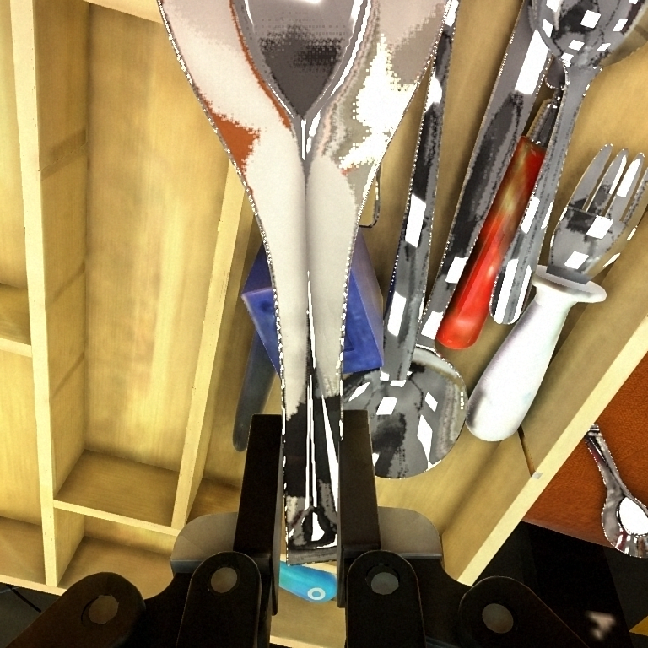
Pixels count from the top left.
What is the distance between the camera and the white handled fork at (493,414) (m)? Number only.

0.238

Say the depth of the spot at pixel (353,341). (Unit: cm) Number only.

18.6

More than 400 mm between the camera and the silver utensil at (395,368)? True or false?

False

